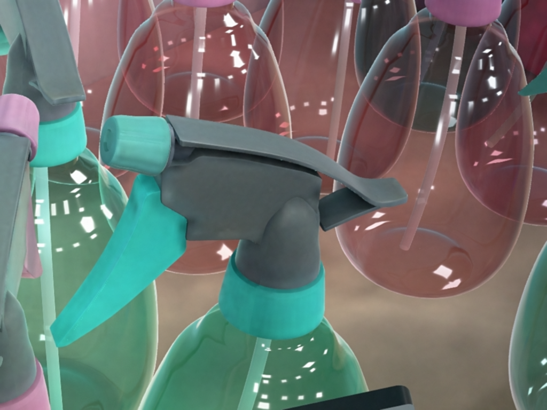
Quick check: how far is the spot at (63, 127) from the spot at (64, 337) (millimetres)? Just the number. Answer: 99
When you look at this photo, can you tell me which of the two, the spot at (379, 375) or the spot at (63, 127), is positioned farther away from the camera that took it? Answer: spot at (379, 375)
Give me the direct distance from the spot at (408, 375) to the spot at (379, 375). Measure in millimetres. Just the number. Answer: 13
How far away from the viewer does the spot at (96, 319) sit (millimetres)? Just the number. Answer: 391
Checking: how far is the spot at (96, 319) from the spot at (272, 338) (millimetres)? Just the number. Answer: 51
